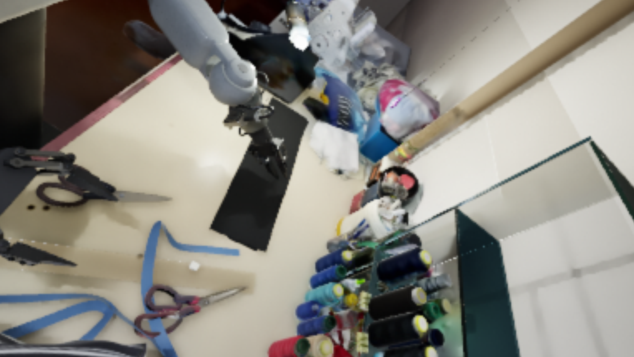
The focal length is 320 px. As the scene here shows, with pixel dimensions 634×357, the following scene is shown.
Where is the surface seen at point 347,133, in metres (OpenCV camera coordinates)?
(0.130, -0.164, 1.140)

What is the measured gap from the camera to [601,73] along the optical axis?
0.602 metres

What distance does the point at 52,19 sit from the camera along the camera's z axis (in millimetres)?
1607

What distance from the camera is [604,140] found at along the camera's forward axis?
520 mm

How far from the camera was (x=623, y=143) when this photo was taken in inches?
19.25

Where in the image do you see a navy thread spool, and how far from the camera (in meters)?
[420, 261], 0.596 meters

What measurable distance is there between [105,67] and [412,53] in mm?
1603

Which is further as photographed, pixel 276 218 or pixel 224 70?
pixel 276 218

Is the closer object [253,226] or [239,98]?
[239,98]

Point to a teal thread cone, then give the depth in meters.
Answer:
(322, 296), 0.725 meters

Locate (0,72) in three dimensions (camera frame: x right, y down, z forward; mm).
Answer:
(-461, -160, 522)

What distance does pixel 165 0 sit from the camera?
2.099ft

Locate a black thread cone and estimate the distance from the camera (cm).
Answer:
(405, 296), 54.3 cm

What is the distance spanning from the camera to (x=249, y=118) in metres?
0.681

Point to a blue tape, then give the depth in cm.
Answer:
(166,347), 58.9 cm

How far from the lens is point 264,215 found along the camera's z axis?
83.5 centimetres

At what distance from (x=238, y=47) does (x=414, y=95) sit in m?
0.607

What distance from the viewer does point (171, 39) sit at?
679mm

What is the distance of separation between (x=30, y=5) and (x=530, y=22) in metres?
1.199

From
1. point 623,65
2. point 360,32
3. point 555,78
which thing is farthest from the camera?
point 360,32

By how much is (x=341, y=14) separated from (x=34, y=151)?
1.074 m
